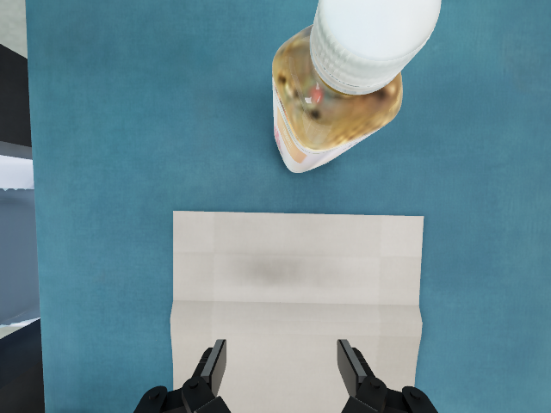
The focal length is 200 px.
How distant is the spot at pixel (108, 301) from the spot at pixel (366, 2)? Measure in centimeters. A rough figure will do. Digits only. 35
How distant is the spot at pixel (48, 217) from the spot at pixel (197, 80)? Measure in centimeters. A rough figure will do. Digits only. 24
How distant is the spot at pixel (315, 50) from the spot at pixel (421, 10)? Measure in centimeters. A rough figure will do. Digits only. 3
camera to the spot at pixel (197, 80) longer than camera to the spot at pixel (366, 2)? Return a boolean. True
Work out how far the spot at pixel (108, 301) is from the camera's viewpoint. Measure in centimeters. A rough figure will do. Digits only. 25
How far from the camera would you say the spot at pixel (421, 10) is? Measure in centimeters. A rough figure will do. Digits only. 6
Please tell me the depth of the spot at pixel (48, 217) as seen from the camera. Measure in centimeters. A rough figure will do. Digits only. 25
